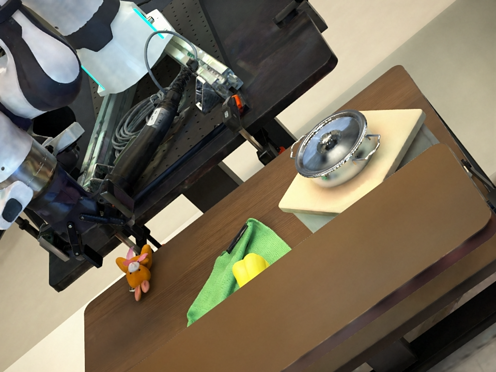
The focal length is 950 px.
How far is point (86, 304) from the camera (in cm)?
308.3
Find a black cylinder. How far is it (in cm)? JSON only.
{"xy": [136, 147], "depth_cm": 154.0}
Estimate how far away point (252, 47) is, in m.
1.637
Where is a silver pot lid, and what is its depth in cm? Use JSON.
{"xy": [327, 147], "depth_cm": 107.9}
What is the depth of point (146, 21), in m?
1.686
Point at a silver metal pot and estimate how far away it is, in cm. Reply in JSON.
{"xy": [345, 169], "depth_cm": 105.2}
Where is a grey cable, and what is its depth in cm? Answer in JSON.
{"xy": [165, 32], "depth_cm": 160.7}
